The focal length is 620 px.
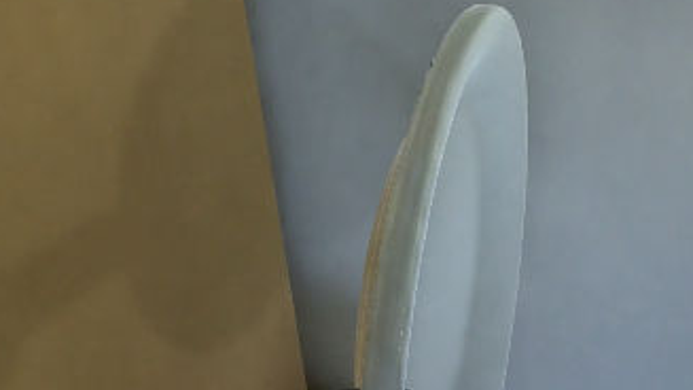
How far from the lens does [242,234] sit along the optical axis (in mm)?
377

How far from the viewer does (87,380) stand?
268 millimetres

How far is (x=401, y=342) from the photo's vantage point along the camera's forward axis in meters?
0.137

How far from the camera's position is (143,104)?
0.890 feet

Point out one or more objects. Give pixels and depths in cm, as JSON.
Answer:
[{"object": "white plate", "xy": [465, 299], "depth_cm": 28.0}]

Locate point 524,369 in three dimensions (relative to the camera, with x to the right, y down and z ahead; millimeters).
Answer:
(119, 113, 443)

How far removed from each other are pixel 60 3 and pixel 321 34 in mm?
167

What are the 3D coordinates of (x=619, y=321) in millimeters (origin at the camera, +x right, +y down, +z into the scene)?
(165, 72, 395)

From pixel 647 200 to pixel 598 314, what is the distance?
87mm

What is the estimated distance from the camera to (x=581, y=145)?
0.341 metres

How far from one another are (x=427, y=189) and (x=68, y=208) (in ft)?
0.529

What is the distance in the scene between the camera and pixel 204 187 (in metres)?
0.329

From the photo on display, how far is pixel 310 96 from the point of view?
381mm

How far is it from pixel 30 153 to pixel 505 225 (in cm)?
20.9

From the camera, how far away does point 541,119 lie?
34.0 cm
